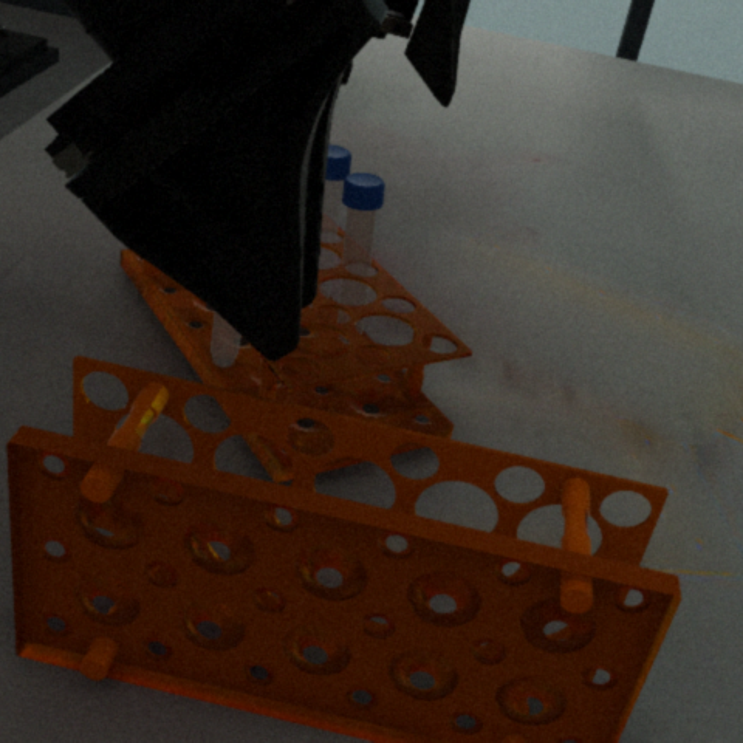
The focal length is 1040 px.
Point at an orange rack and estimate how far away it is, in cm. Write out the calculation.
Location: (441, 558)
Edges: (9, 500), (659, 646)
Apparent size = √((659 − 9)² + (646 − 500)²) = 666 px
Real size ≈ 22.2 cm
Distance = focal length × real size ÷ apparent size = 1040 × 22.2 ÷ 666 = 34.7 cm
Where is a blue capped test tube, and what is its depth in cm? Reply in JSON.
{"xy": [359, 249], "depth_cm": 54.0}
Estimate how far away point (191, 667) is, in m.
0.380
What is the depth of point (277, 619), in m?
0.360
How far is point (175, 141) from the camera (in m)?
0.279
